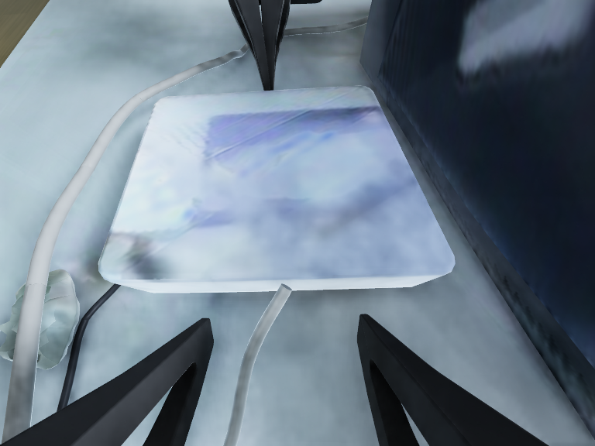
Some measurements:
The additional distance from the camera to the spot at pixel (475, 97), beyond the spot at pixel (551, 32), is 2.9 cm.
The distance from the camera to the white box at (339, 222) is 9.2 cm.
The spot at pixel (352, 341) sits 10.6 cm from the camera.
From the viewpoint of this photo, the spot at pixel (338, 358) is 10.3 cm away.
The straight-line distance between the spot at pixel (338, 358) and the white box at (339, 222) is 6.6 cm.
